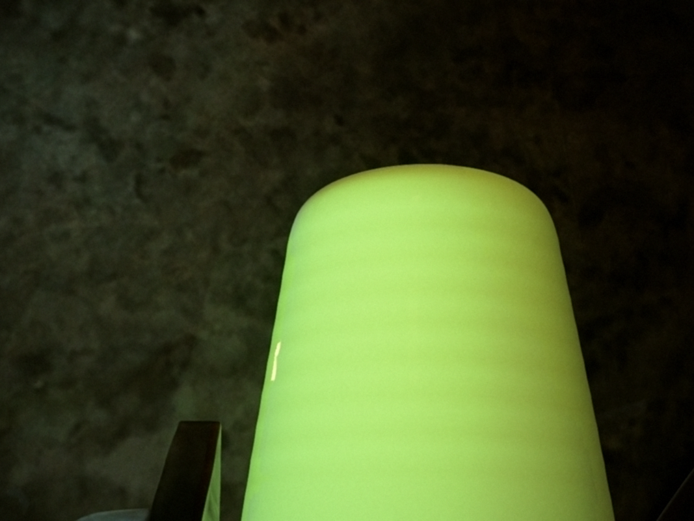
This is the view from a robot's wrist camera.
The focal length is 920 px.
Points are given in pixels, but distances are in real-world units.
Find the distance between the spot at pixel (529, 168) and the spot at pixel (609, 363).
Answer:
59 mm
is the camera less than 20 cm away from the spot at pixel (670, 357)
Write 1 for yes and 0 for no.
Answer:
0
